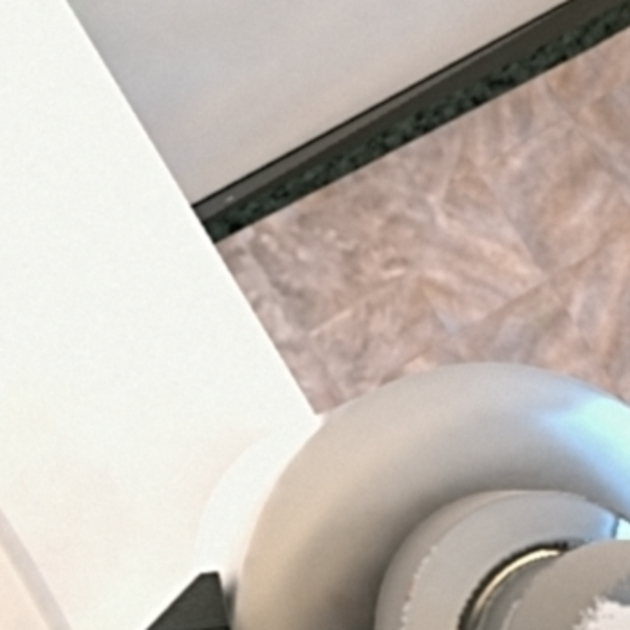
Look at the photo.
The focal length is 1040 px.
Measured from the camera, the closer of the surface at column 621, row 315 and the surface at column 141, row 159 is the surface at column 141, row 159.
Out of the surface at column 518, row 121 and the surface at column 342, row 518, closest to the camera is the surface at column 342, row 518.
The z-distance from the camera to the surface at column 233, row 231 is 1.2 m.
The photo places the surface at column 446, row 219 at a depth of 1.2 m.
